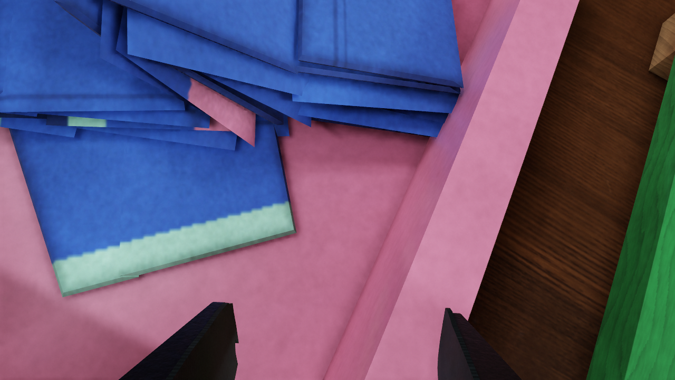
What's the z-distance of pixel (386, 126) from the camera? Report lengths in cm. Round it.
24

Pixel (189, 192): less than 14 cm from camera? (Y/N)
N

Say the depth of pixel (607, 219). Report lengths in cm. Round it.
27

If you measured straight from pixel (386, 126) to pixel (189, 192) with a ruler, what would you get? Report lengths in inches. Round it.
4

